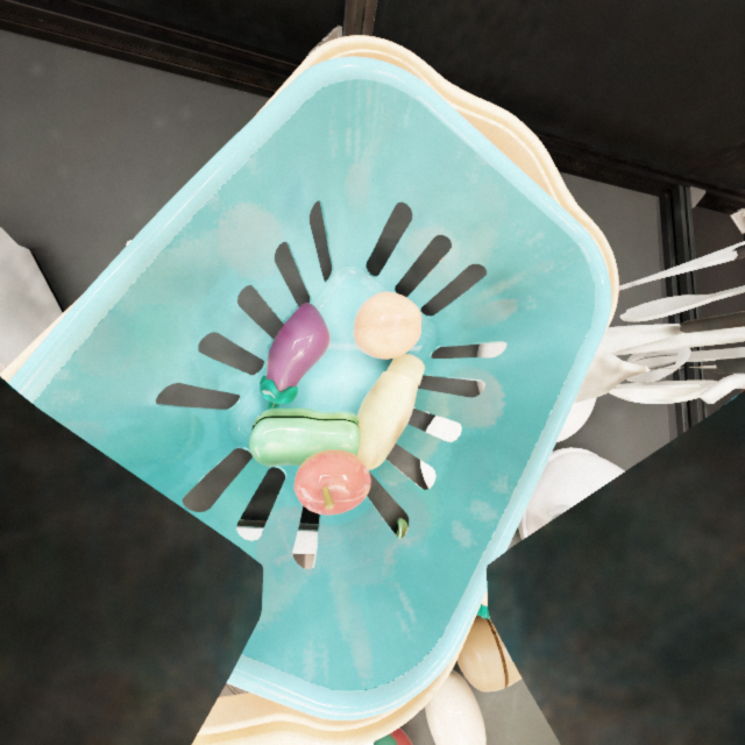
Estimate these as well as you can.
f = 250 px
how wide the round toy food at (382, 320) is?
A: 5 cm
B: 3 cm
A
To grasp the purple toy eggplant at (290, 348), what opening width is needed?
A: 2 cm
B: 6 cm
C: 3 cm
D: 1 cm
C
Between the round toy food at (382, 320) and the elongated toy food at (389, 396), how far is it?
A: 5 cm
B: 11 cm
A
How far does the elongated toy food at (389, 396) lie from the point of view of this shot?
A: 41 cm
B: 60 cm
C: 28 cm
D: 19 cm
D
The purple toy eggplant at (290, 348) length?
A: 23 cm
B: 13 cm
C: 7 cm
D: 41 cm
C
